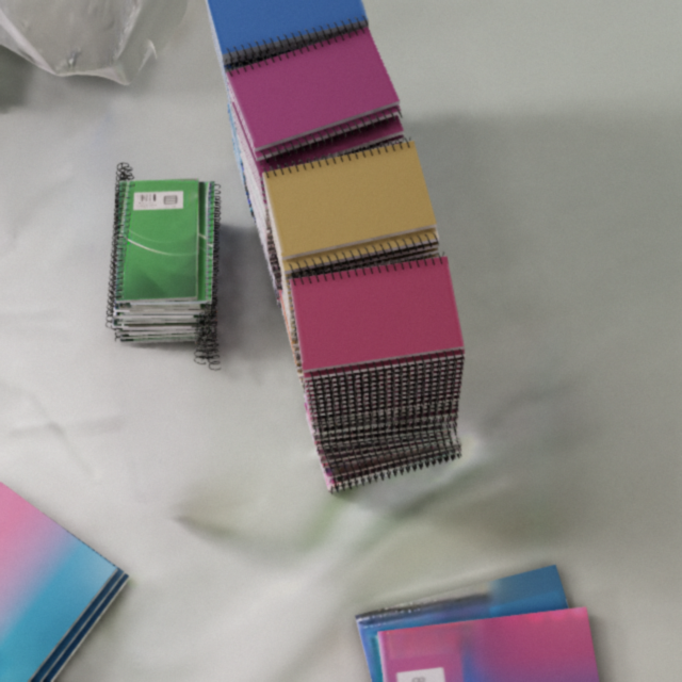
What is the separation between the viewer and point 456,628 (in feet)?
4.561

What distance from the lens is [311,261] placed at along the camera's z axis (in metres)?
1.231

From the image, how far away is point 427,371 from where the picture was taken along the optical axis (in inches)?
48.33

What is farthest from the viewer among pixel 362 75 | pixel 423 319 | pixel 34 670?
pixel 34 670

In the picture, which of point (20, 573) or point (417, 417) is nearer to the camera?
point (417, 417)

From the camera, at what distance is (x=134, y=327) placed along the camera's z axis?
148.9cm

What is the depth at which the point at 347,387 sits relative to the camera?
122.8 cm

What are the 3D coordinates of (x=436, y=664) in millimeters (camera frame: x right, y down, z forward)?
(87, 296, 1378)

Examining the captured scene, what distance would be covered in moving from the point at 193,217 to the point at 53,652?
433mm

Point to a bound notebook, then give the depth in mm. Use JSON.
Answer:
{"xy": [150, 262], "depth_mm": 1449}

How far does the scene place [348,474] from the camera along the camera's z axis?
4.649ft

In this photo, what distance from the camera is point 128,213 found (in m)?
1.471

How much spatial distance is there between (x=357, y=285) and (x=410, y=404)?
13.3 cm

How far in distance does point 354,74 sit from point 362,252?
16.5 cm

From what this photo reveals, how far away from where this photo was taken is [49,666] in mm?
1389

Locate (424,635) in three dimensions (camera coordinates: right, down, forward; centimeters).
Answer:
(7.7, 27.2, 138.8)

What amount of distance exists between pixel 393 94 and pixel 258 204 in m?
0.173
